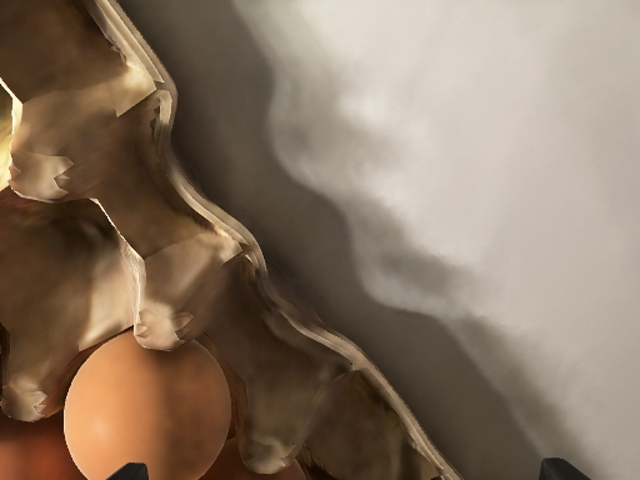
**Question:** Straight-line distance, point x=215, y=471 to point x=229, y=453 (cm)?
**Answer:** 0.8 cm

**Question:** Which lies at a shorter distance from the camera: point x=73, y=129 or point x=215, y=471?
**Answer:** Point x=73, y=129

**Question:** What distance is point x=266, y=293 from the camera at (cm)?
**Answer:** 21.0 cm

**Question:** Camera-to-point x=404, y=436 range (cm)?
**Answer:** 24.4 cm

